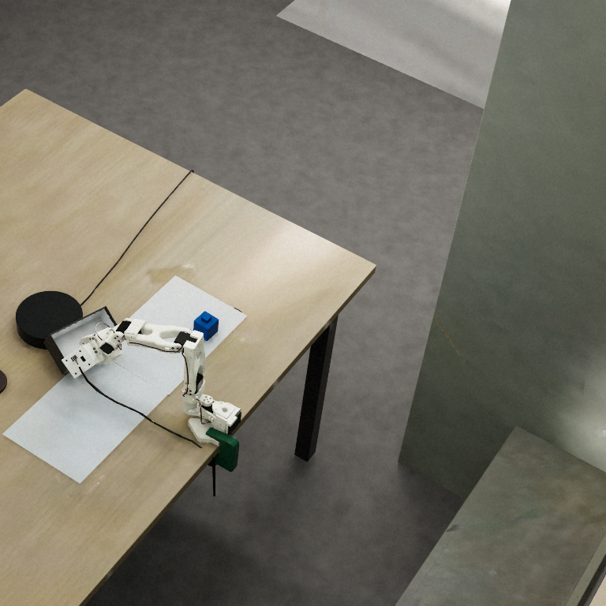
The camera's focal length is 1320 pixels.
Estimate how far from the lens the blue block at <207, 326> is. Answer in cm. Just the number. 299
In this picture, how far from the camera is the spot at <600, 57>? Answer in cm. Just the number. 261
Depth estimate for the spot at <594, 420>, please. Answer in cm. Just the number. 324
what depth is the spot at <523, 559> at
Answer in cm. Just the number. 312
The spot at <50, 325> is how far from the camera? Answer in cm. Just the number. 296
